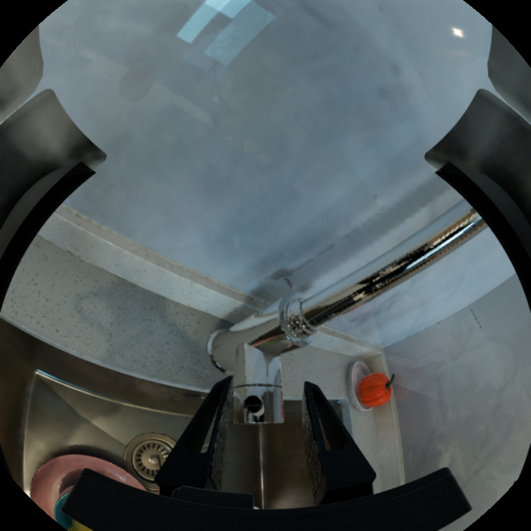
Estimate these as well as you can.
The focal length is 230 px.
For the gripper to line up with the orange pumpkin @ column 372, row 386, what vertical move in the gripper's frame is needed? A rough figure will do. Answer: 8 inches down.
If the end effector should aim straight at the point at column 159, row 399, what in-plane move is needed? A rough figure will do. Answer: 6 inches left; 5 inches down.
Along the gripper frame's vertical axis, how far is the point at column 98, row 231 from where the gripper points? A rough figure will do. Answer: 3 inches up.
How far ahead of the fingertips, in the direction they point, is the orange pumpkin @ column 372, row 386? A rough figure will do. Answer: 7 inches.
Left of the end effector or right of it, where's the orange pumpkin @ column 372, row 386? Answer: Right.
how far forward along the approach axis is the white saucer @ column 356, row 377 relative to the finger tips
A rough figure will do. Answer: 9 inches.
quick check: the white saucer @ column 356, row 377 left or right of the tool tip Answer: Right.
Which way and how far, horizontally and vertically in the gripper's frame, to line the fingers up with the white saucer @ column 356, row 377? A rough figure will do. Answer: 7 inches right; 8 inches down.
